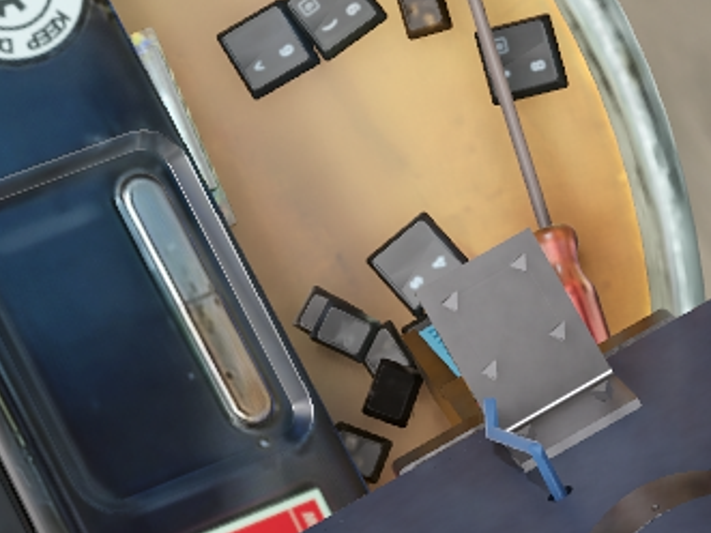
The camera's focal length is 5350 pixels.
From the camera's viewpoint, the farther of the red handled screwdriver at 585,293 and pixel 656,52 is pixel 656,52.
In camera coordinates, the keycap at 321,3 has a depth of 4 feet.
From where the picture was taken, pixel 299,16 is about 4 feet away.
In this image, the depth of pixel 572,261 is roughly 4 feet.
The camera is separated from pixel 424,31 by 4 feet.
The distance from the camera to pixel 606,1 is 4 feet.
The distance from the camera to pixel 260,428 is 4 feet.
